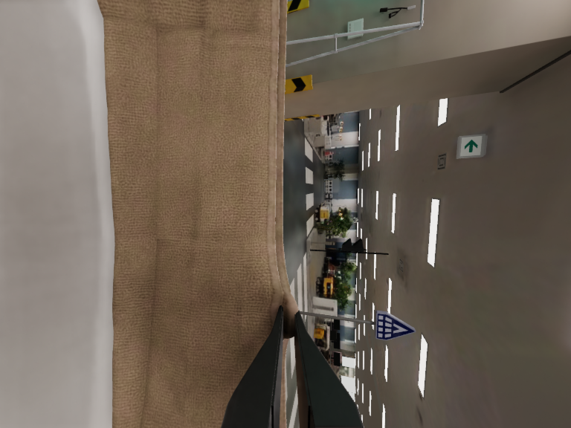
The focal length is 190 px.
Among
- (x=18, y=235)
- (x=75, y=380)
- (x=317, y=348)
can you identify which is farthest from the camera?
(x=75, y=380)

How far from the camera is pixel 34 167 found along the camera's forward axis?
0.141 m

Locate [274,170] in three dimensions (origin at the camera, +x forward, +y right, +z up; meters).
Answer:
(0.172, -0.010, 0.040)

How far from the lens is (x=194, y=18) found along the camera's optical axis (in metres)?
0.173

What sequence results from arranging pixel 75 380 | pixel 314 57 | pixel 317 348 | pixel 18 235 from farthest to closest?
1. pixel 314 57
2. pixel 75 380
3. pixel 18 235
4. pixel 317 348

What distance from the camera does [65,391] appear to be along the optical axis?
157 millimetres

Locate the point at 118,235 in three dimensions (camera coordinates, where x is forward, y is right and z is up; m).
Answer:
(0.178, -0.160, -0.021)

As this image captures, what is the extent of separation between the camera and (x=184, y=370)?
0.167 meters

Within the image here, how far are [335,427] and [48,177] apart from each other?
0.249 m

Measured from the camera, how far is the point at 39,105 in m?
0.144

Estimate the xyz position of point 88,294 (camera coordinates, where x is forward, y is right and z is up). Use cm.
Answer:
(17.2, -18.2, -7.4)

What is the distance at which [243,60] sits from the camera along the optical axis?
0.175 metres

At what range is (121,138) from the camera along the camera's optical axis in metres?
0.173

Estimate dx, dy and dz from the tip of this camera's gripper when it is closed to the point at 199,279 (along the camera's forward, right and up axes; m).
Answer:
(0.016, -0.081, 0.021)

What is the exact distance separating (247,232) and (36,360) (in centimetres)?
18.5

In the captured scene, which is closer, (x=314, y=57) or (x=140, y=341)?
(x=140, y=341)

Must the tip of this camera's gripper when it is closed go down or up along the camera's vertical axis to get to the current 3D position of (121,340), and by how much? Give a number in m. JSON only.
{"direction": "down", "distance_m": 0.039}

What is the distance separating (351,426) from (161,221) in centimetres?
19.6

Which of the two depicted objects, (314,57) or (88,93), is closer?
(88,93)

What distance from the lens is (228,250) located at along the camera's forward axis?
167mm

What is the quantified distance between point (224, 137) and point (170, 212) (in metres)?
0.088

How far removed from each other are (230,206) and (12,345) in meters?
0.179

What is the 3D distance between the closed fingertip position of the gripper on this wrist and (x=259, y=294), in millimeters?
28

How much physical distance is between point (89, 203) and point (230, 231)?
13.4cm

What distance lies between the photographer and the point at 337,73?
1607 mm

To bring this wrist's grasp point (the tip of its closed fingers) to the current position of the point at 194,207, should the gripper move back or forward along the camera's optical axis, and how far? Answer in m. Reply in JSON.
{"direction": "forward", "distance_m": 0.022}
